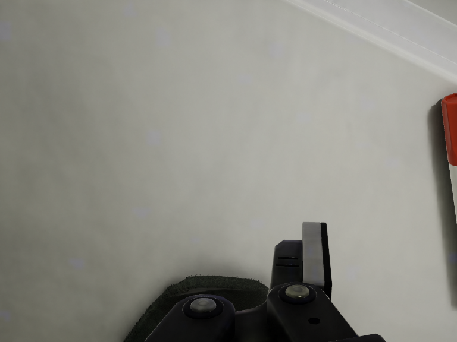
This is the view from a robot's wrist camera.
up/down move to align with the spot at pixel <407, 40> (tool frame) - up 4 cm
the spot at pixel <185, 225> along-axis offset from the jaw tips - 18 cm
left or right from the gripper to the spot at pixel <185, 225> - left
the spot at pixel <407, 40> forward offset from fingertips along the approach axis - 22 cm
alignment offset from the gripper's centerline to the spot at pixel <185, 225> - left 10 cm / down 7 cm
